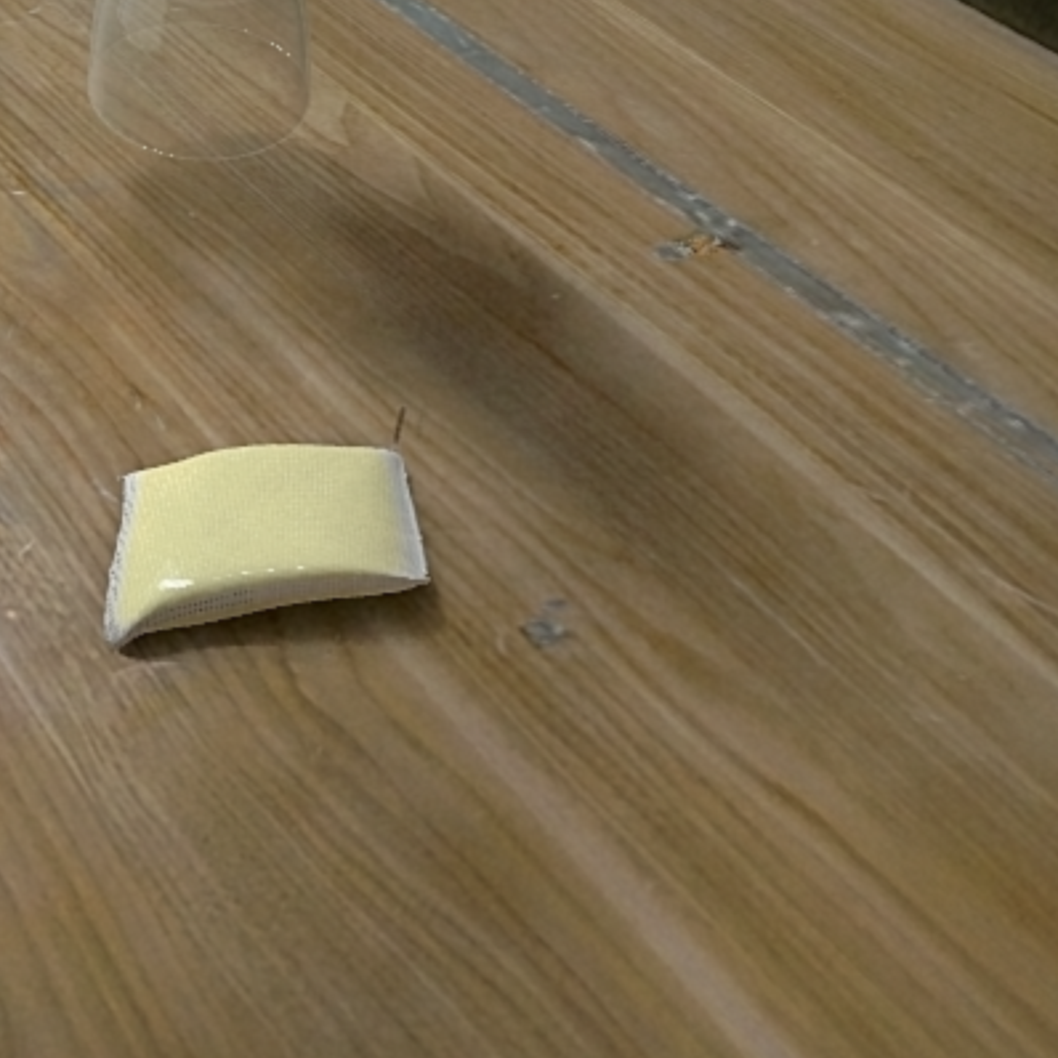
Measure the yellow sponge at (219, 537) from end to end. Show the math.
Actual size ≈ 10.3 cm
Edge pixels: (114, 559), (411, 499)
Size in pixels = sqrt((411 - 114)^2 + (559 - 499)^2) = 303 px
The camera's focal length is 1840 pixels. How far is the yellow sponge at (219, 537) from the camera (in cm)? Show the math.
Depth = focal length * actual size / size in pixels = 1840 * 10.3 / 303 = 62.5 cm
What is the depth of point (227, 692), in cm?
57.1
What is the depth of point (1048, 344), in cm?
74.7
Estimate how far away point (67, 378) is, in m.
0.69
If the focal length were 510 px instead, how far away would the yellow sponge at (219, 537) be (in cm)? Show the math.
Depth = focal length * actual size / size in pixels = 510 * 10.3 / 303 = 17.3 cm
